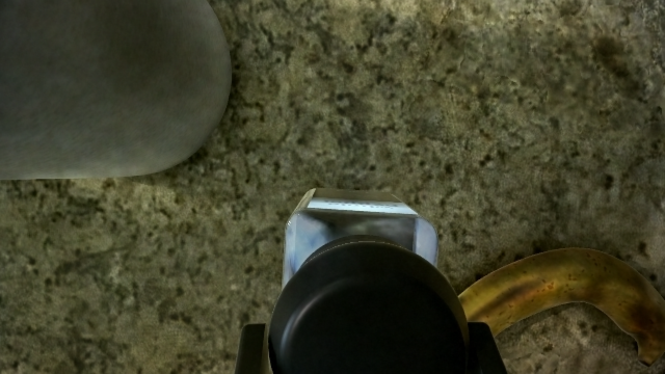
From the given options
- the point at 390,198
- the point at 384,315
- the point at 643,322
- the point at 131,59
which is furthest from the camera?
the point at 643,322

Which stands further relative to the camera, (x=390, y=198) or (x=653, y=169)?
(x=653, y=169)

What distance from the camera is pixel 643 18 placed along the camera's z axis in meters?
0.332

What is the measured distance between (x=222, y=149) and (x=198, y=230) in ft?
0.188

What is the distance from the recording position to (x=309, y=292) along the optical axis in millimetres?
118

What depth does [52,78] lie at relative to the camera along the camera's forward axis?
0.141 meters

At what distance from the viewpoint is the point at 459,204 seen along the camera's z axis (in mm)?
337

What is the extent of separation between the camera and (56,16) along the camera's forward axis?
13.0cm

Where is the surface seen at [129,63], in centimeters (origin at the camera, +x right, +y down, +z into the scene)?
(-7.3, -4.4, 18.0)

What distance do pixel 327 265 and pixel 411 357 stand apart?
2.9 centimetres

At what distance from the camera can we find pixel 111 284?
34.0cm

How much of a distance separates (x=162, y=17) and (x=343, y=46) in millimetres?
156

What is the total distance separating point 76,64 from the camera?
149 millimetres

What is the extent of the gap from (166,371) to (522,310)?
0.780 ft

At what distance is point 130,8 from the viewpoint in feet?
0.559

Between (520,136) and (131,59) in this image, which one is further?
(520,136)

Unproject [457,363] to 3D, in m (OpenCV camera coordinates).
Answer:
(0.029, 0.041, 0.117)

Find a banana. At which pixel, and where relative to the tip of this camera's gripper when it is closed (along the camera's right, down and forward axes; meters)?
(615, 282), offset (0.163, 0.014, 0.162)
